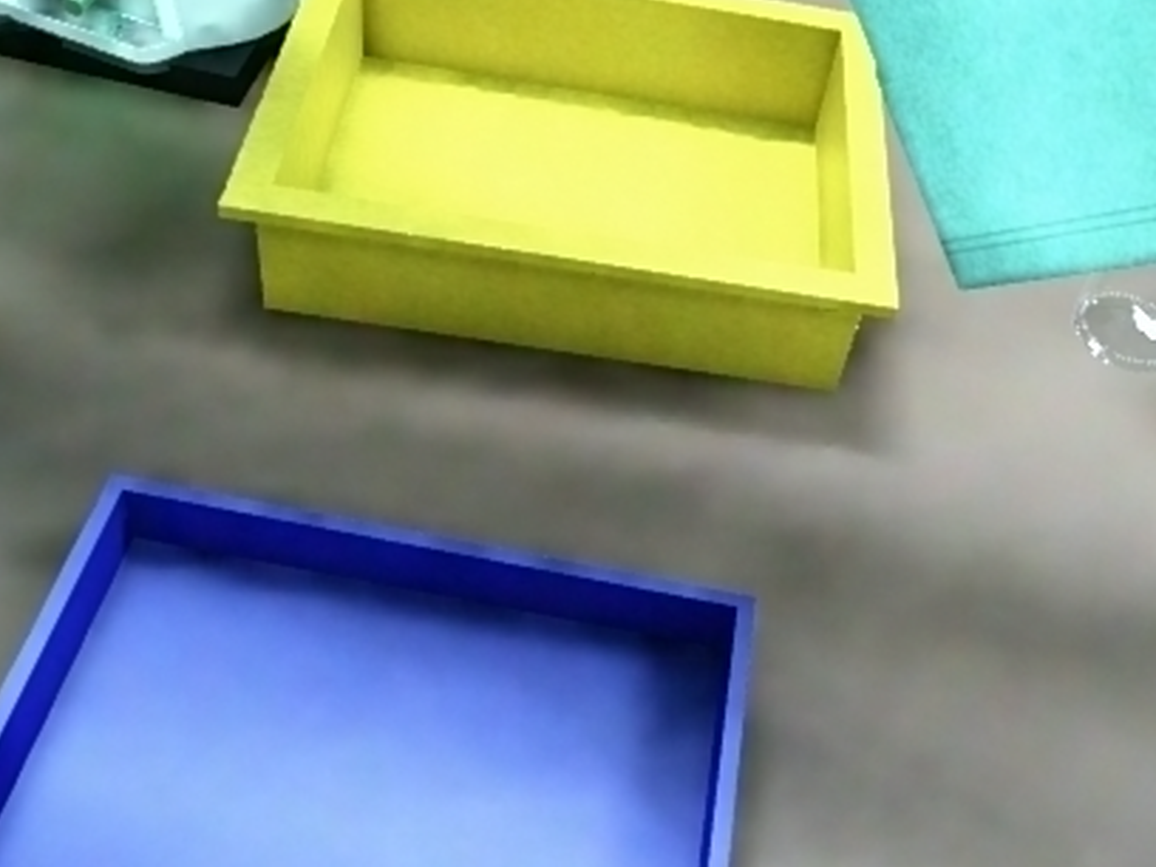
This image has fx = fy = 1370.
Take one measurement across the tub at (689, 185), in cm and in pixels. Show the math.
Real span ≈ 35.3 cm
Opposite edges: (257, 110), (889, 207)
Apparent span = √((889 − 257)² + (207 − 110)²) = 639 px
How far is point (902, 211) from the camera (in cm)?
91.1
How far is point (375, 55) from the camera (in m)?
0.92
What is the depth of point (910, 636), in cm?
69.3
